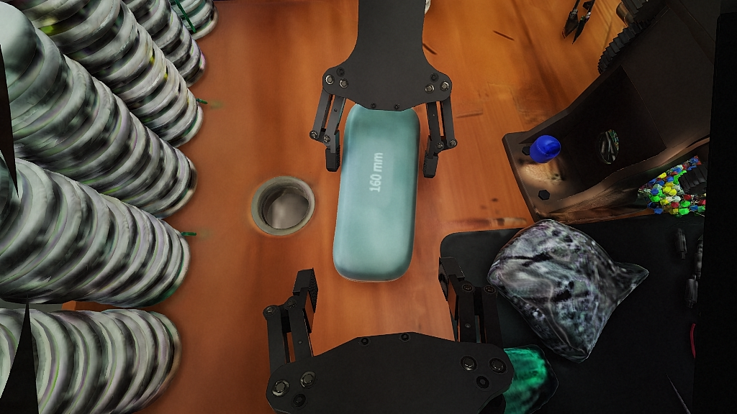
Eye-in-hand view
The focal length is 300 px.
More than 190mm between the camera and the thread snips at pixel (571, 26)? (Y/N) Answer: Y.
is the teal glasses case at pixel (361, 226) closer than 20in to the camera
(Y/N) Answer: Y.
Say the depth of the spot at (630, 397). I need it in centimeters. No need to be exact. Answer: About 22cm.
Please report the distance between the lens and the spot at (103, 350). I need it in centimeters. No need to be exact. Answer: About 17cm.
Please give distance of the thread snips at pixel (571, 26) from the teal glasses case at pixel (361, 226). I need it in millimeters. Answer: About 341mm.
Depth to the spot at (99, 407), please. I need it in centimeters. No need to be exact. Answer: About 17cm.
